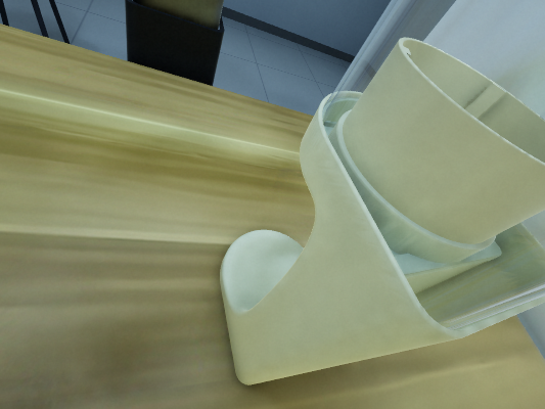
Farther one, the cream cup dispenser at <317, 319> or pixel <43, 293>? pixel <43, 293>
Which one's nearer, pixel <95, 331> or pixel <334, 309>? pixel <334, 309>
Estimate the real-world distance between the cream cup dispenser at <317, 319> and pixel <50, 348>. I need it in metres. 0.187 meters
